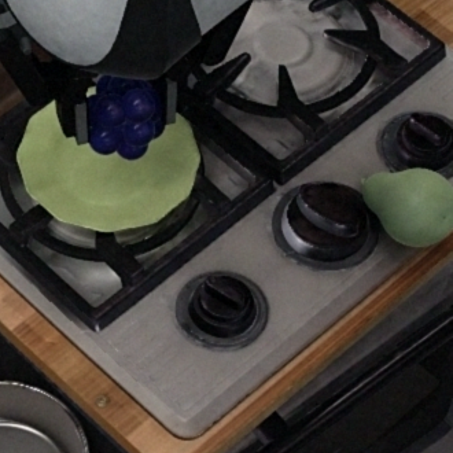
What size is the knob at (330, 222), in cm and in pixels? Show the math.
Actual size ~ 4.7 cm
Edge pixels: (281, 222), (369, 222)
Size in the image = 369 - 281 = 88 px
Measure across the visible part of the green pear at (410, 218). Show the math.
Actual size ~ 4.1 cm
Edge pixels: (404, 170), (414, 247)
Size in the image = sqrt((414 - 404)**2 + (247 - 170)**2) = 78 px
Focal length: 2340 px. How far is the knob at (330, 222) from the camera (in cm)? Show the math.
Distance = focal length * actual size / size in the image = 2340 * 4.7 / 88 = 125.0 cm
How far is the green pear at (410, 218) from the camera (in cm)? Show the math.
Distance = focal length * actual size / size in the image = 2340 * 4.1 / 78 = 123.0 cm
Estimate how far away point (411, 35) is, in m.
1.347
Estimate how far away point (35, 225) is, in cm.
125.9
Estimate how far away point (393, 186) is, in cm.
124.7
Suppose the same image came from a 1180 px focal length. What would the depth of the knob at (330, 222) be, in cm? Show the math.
Distance = focal length * actual size / size in the image = 1180 * 4.7 / 88 = 63.0 cm
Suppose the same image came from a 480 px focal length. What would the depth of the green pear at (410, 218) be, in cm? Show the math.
Distance = focal length * actual size / size in the image = 480 * 4.1 / 78 = 25.2 cm
